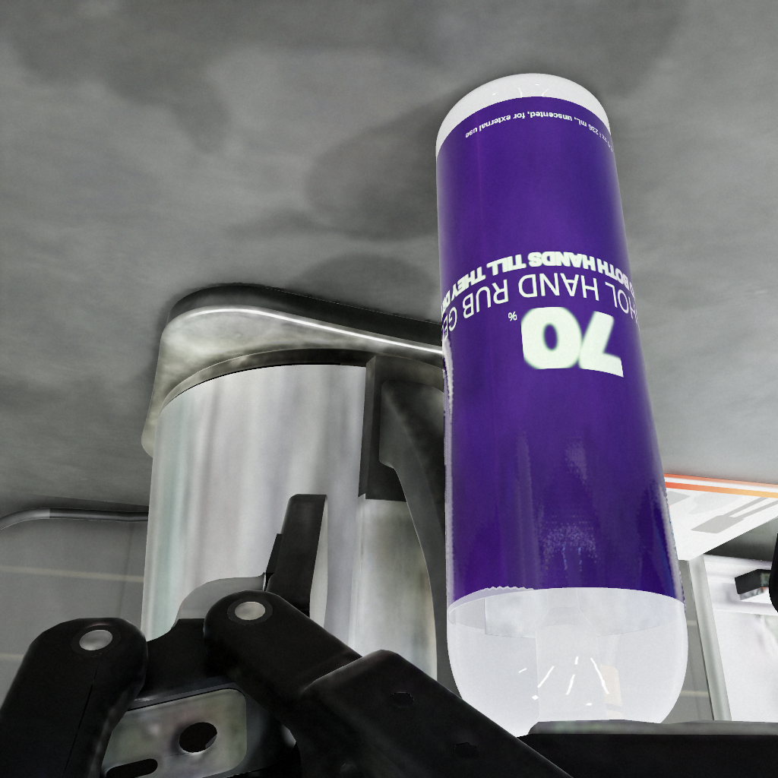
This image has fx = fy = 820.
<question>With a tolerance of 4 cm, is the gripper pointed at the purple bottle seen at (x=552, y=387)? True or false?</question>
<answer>True</answer>
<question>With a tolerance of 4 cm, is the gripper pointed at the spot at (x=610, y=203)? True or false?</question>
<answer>False</answer>
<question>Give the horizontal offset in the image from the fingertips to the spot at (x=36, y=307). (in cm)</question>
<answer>Left by 16.1 cm</answer>
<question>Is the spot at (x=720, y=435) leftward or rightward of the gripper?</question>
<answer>Right</answer>
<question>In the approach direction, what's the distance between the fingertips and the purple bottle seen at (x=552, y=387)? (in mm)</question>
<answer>Around 6 mm</answer>
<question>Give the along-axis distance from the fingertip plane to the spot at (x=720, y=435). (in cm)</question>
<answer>Around 22.8 cm</answer>
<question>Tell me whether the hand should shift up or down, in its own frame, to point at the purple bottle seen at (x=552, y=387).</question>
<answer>Up</answer>
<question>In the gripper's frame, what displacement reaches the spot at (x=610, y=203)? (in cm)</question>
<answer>Right by 2.3 cm, up by 5.7 cm, forward by 4.8 cm</answer>
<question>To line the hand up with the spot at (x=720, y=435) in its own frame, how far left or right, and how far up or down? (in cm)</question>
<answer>Right by 13.8 cm, down by 7.3 cm</answer>
